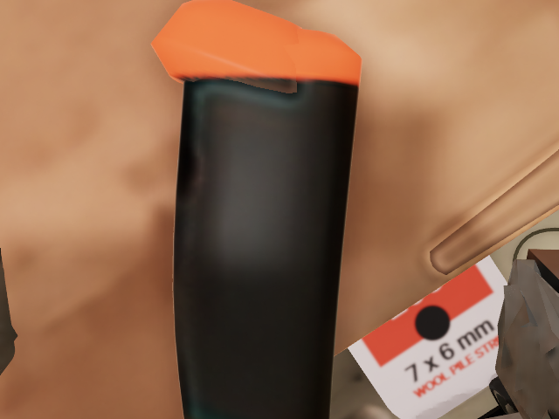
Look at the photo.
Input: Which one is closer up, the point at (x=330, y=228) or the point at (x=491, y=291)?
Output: the point at (x=330, y=228)
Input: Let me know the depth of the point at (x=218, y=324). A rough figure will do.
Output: 5in
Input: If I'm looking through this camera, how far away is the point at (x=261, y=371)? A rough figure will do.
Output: 5in
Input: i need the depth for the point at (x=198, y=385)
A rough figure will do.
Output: 5in
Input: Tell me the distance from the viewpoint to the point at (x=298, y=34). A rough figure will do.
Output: 5in
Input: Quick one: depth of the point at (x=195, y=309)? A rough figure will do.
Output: 5in
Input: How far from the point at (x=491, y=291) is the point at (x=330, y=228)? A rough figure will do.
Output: 34in
